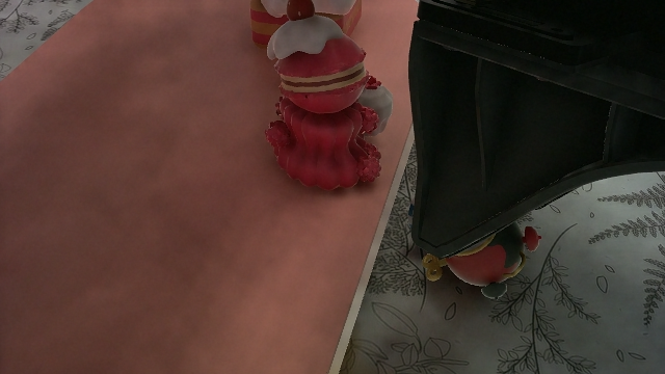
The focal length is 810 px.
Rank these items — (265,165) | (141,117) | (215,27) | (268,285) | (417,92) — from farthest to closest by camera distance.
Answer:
(215,27) → (141,117) → (265,165) → (268,285) → (417,92)

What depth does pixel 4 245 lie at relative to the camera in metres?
0.272

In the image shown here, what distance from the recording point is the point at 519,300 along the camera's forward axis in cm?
29.5

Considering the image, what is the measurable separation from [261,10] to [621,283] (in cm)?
19.1

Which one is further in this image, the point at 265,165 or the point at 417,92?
the point at 265,165

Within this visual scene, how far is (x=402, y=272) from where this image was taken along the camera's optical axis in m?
0.306

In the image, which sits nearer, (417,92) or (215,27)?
(417,92)

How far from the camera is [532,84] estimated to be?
227 millimetres

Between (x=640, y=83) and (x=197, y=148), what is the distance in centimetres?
17.5

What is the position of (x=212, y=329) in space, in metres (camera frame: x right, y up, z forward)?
(-0.036, -0.043, 0.244)

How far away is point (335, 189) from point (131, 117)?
9.6cm

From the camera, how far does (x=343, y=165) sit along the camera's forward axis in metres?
0.291

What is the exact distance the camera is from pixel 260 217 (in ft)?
0.932

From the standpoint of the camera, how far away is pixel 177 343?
0.785ft

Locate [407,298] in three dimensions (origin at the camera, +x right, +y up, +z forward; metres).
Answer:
(0.027, -0.041, 0.295)

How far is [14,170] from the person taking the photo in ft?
0.999

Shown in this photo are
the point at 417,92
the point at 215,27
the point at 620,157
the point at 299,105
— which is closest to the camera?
the point at 620,157

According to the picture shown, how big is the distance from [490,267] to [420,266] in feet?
0.110

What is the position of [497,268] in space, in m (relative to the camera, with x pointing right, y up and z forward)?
(0.058, -0.029, 0.284)

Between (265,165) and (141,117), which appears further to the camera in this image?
(141,117)

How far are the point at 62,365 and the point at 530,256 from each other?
175 millimetres

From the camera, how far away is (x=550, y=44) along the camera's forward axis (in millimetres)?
198
